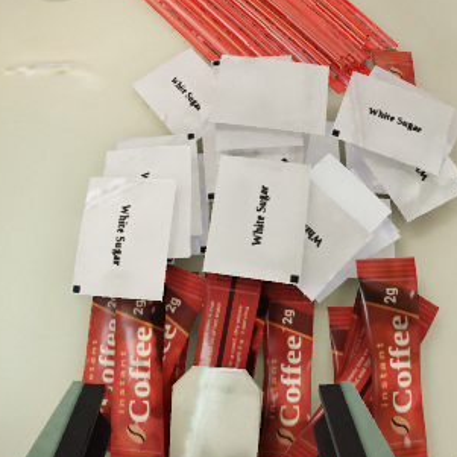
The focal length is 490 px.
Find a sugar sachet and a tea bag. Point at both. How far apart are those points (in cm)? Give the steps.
Sugar sachet: at (120, 255), depth ≈ 21.6 cm
Tea bag: at (220, 433), depth ≈ 20.0 cm
Gap in the image plane ≈ 8.9 cm
Depth gap = 21.6 - 20.0 = 1.6 cm
Straight-line distance = √(gap in the image plane² + depth gap²) = √(8.9² + 1.6²) = 9.0 cm
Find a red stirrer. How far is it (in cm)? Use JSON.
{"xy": [269, 43], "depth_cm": 27.2}
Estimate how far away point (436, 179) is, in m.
0.228
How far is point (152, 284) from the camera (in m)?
0.214
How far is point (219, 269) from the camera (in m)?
0.213
